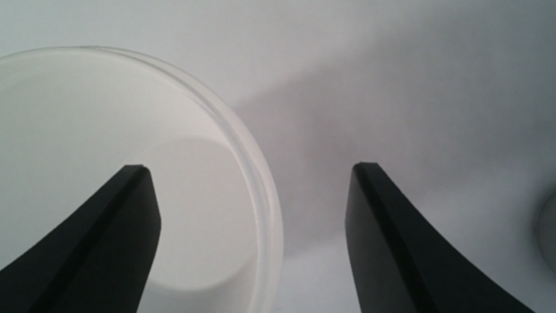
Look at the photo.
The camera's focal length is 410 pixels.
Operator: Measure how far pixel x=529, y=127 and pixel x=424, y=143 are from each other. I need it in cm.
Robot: 6.2 centimeters
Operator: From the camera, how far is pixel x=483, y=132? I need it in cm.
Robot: 23.9 centimeters
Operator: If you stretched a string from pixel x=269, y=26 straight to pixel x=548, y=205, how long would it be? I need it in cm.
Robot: 18.6 centimeters
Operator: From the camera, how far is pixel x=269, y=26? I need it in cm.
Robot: 24.4 centimeters
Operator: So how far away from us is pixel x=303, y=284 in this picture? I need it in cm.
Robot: 23.3 centimeters
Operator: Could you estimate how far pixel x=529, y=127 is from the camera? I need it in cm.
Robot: 24.0 centimeters
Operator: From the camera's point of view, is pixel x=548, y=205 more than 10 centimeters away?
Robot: yes
